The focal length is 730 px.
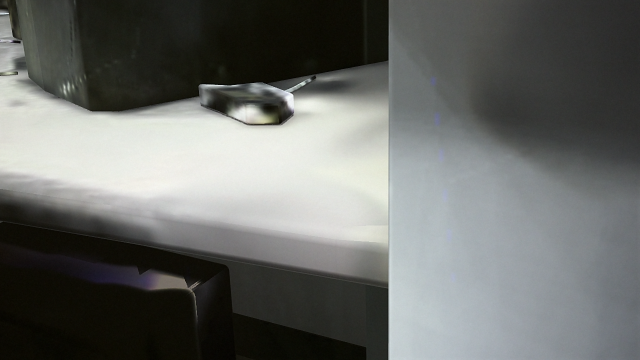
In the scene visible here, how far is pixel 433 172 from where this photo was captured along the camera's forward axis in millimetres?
155

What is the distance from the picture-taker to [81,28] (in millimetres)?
579

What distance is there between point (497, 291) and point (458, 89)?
0.145 ft

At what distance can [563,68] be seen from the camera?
135 millimetres

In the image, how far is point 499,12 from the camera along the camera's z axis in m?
0.137

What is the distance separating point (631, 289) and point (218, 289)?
1314 millimetres

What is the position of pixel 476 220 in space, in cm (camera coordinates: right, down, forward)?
(3.3, 0.9, 15.3)

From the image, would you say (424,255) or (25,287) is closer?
(424,255)

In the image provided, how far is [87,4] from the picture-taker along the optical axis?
57.1cm

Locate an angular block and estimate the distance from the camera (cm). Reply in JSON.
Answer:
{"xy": [254, 99], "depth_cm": 55.4}

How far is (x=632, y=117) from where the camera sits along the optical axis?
13.1 centimetres

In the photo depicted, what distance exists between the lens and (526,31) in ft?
0.446

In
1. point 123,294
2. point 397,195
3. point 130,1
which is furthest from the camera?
point 123,294

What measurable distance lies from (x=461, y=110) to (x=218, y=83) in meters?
0.521

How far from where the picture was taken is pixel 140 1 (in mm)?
587

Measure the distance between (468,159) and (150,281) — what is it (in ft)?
4.260

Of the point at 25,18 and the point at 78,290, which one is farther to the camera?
the point at 78,290

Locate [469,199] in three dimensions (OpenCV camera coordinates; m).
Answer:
(0.031, 0.004, 0.152)
